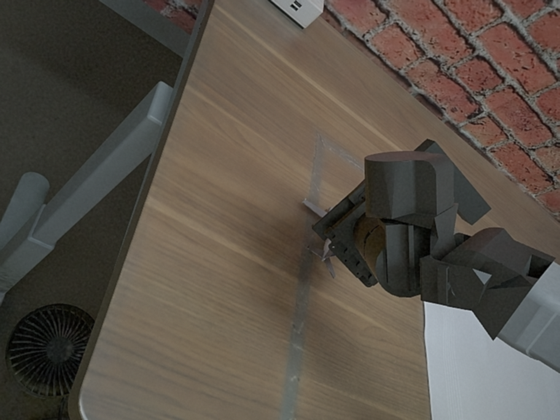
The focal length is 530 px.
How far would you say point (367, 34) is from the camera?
0.960 metres

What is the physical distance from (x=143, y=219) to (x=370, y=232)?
0.223 metres

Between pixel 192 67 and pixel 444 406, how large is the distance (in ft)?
1.844

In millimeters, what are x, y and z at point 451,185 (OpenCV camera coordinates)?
(143, -20, 444)

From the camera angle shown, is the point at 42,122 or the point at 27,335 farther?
the point at 42,122

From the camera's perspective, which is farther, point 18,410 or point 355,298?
point 18,410

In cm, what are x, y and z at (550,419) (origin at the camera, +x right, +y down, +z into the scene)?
(46.3, 35.8, 90.7)

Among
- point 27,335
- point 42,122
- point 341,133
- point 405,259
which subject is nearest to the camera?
point 405,259

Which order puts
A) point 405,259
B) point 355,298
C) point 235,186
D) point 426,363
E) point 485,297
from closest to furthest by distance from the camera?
point 485,297 < point 405,259 < point 235,186 < point 355,298 < point 426,363

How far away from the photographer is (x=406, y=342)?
730mm

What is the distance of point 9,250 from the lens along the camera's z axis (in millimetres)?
1031

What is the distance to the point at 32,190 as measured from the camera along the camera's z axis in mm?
1343

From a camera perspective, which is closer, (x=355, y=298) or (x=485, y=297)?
(x=485, y=297)

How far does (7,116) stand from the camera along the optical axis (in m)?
1.412

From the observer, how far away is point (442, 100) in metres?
1.059

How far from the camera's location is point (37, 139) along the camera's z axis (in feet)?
4.733

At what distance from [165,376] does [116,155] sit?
1.146ft

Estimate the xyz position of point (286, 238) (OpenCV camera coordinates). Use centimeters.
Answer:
(0.9, 3.5, 65.3)

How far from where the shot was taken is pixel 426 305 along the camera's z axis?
0.790 m

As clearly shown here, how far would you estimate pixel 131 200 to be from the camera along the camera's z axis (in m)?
1.565

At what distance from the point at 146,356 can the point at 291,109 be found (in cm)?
42.0

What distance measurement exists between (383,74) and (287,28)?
242 millimetres

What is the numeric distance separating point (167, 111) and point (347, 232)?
280mm
